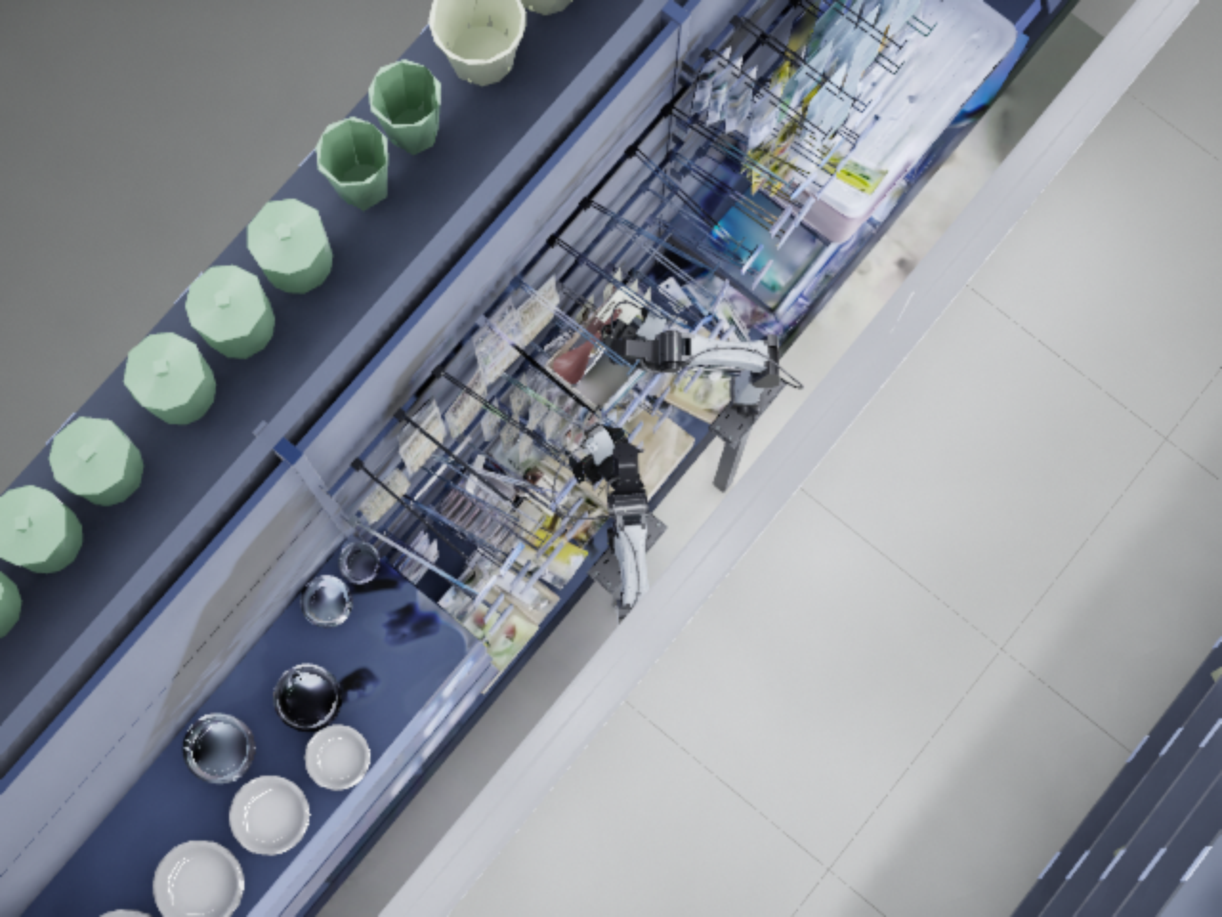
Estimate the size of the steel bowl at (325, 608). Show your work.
Physical size ≈ 12.3 cm
Edges: (303, 590), (349, 613)
Apparent size = √((349 − 303)² + (613 − 590)²) = 51 px
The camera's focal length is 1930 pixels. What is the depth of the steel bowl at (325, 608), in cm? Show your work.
Distance from the camera = focal length × physical size / apparent size = 1930 × 12.3 / 51 = 465.5 cm
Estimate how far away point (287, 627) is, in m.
4.608
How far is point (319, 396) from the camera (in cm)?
386.5
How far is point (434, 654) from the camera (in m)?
4.598
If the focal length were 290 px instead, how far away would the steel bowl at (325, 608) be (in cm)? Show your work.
Distance from the camera = focal length × physical size / apparent size = 290 × 12.3 / 51 = 69.9 cm
